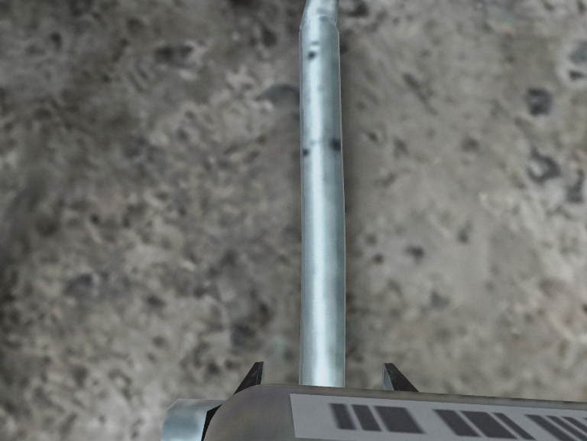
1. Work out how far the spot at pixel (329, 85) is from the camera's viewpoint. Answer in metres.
0.23 metres
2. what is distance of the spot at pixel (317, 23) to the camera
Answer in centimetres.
23 centimetres
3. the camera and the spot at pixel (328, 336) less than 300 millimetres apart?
Yes
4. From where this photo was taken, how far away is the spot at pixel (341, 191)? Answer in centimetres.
22 centimetres
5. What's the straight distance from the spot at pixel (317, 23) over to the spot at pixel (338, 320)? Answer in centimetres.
11 centimetres
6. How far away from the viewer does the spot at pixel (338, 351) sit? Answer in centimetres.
21 centimetres
